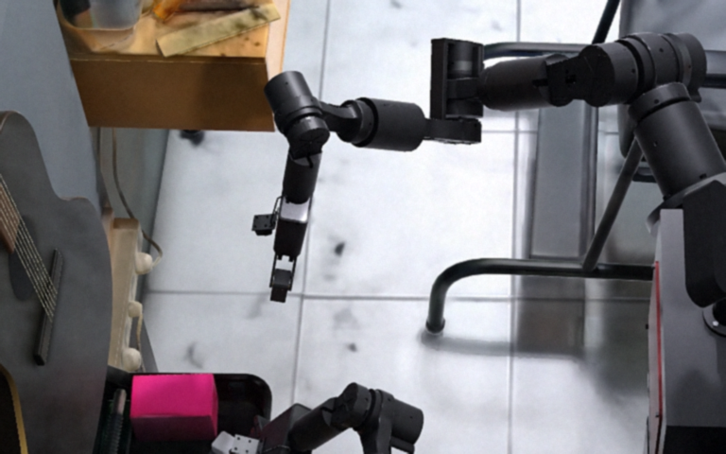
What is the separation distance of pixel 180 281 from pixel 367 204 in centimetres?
40.0

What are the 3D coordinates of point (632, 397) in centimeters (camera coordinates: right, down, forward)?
(49.6, 31.3, 377.9)

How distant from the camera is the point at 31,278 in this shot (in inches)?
93.67

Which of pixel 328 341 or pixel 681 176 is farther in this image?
pixel 328 341

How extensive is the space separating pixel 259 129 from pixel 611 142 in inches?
43.05

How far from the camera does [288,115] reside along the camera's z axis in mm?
2793

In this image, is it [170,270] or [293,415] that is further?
[170,270]

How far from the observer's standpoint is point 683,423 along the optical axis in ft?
7.985

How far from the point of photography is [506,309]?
390.5 cm

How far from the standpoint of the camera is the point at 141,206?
3.927 metres

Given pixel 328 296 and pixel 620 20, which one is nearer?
pixel 620 20

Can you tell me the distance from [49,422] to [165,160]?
175.2cm

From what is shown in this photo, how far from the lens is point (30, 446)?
7.792ft

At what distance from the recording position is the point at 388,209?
4.054 metres

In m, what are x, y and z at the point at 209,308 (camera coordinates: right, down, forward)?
(-0.295, 0.157, 3.948)

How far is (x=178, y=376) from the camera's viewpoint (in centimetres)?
306.9

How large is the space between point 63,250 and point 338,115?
1.681ft
